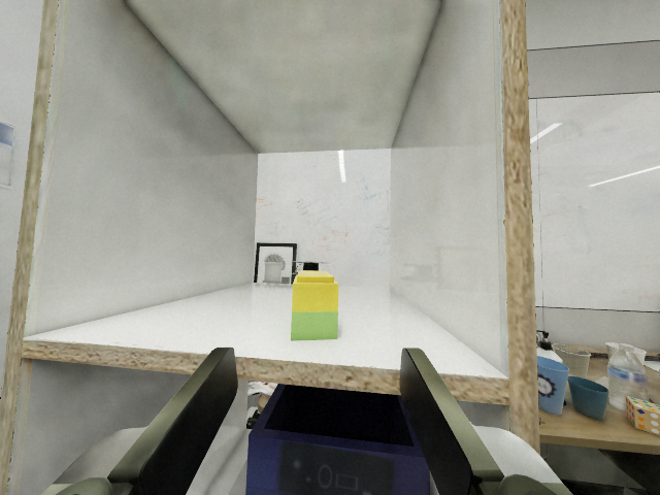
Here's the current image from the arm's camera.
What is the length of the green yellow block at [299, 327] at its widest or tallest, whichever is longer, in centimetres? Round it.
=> I'd guess 3 centimetres.
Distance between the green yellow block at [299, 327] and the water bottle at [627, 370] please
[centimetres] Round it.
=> They're about 105 centimetres apart.
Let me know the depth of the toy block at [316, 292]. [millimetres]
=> The depth is 134 millimetres.
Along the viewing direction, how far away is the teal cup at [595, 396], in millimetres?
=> Close to 543 millimetres.
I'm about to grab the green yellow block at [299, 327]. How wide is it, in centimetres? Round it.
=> I'd put it at 2 centimetres.
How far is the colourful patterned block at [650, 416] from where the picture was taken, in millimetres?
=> Somewhere near 508 millimetres.
